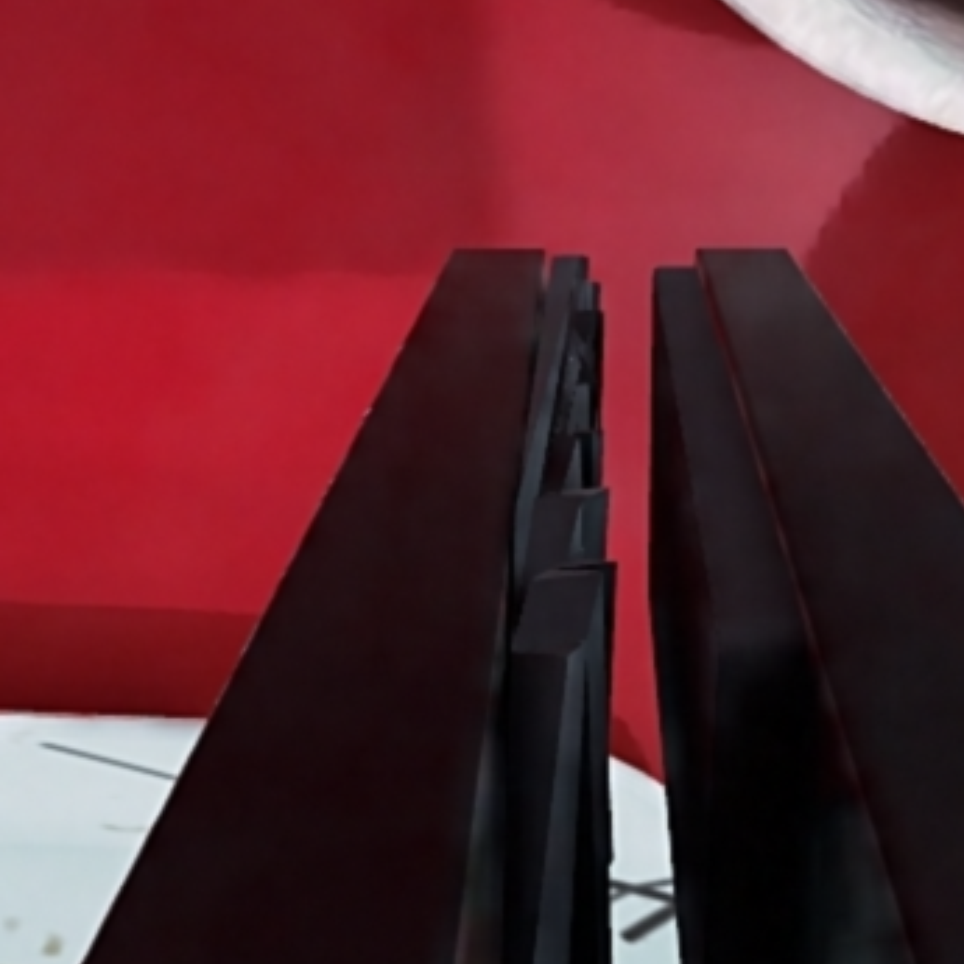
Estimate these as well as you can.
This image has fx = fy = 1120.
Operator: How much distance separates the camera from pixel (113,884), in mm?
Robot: Looks like 182mm.
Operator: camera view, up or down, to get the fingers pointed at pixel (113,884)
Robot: Needs to go down.
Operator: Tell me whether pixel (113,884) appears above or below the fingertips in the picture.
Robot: Pixel (113,884) appears below the fingertips in the picture.
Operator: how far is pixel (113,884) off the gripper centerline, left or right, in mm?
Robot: Roughly 82mm to the left for pixel (113,884).
